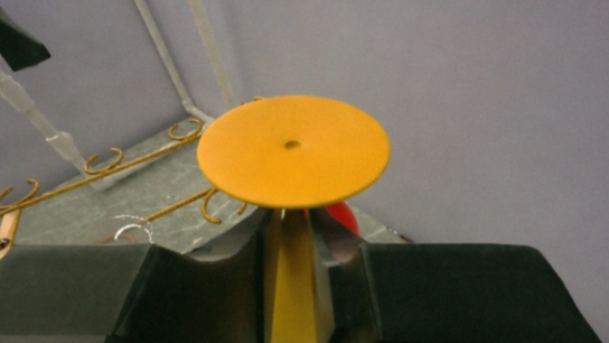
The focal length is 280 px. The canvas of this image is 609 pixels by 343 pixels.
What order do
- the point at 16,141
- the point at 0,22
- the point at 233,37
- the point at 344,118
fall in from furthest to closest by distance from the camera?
1. the point at 16,141
2. the point at 233,37
3. the point at 0,22
4. the point at 344,118

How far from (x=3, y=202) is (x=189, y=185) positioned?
0.55m

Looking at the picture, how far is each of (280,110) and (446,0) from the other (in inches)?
9.86

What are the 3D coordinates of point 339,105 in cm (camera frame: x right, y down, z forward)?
(1.6, -3.1, 13.0)

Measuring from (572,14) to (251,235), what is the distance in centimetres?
29.8

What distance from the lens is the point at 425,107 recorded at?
1.168 feet

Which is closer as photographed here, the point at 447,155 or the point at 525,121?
the point at 525,121

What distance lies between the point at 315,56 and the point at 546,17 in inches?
11.11

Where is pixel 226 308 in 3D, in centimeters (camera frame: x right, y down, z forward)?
(-1.7, 3.0, 5.9)

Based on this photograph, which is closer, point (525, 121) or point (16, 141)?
point (525, 121)

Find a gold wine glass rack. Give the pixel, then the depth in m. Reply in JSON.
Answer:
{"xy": [9, 235], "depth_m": 0.193}

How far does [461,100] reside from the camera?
1.052 ft

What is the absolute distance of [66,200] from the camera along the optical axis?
2.339 ft

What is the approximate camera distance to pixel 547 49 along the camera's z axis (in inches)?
9.71

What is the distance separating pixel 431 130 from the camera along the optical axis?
369mm

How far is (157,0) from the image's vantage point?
767 mm

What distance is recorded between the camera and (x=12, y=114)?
0.67 meters

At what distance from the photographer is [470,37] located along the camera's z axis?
0.28 metres
